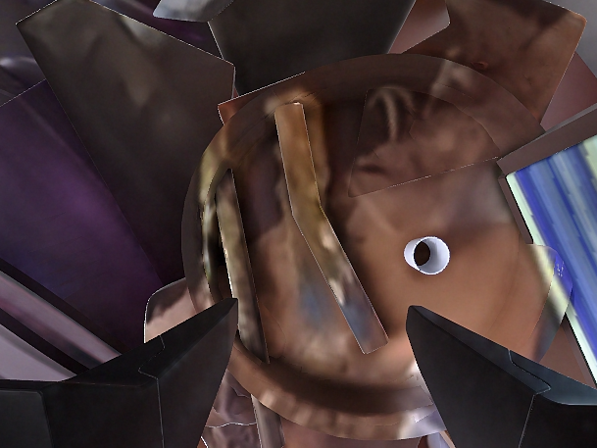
how far is it the small white hollow cylinder @ column 438, row 252 to the bent flat stick @ column 290, row 122
[millimeters]
119 millimeters
The small white hollow cylinder @ column 438, row 252 is how far from the camera in millimeters?
174 millimeters
What's the camera depth reading for the bent flat stick @ column 290, row 122 in millimeters?
173 millimeters
Note to self: check how much farther the spot at pixel column 252, row 287 is from the camera than the spot at pixel column 231, row 317. [millimeters]
78 millimeters
In terms of distance from the camera, by what margin does the spot at pixel column 170, row 314 exceed the spot at pixel column 184, row 328 in millimeters?
99 millimeters
The spot at pixel column 497, row 302 or the spot at pixel column 114, row 64: which one is nearer the camera?
the spot at pixel column 497, row 302
Tell me the distance from the camera to the long thin stick @ column 242, row 265. [millimeters]
173 millimeters
